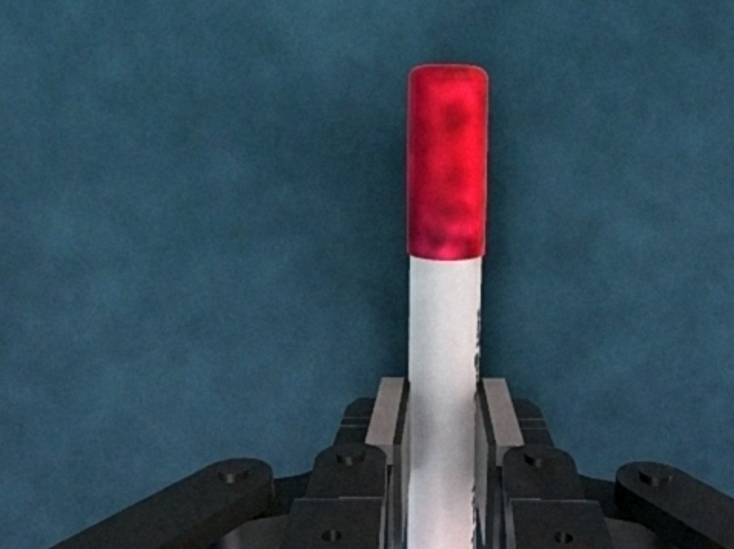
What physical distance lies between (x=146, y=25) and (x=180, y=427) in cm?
9.5

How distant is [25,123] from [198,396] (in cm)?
7.4

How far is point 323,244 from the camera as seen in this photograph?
0.17 m

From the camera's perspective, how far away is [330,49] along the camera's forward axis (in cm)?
15.9

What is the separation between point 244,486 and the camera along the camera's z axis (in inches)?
4.23

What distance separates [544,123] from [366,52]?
0.141 ft

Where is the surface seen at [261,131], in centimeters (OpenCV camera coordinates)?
(-2.3, -3.2, 16.4)

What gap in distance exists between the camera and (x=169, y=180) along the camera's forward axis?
16.8 centimetres

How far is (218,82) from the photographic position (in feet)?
0.53

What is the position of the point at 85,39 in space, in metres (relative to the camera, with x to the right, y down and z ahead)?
(-0.061, -0.051, 0.164)

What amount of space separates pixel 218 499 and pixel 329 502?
0.068 ft

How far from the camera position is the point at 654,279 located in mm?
162

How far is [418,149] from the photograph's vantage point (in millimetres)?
137

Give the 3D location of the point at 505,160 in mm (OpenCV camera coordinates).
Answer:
(32, -26, 160)

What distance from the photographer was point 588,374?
168 mm

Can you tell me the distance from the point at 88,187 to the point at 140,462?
70 mm

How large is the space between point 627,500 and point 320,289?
9.1cm

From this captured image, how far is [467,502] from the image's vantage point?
15.3cm
